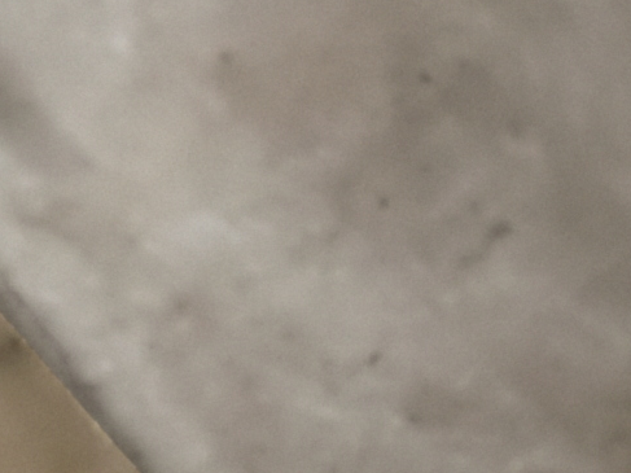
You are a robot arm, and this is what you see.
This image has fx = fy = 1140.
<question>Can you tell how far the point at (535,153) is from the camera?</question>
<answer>about 10.7in</answer>
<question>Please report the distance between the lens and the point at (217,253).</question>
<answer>about 10.6in</answer>
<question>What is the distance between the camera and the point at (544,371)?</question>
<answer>about 10.9in</answer>
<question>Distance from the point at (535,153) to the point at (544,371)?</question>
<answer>about 2.1in</answer>
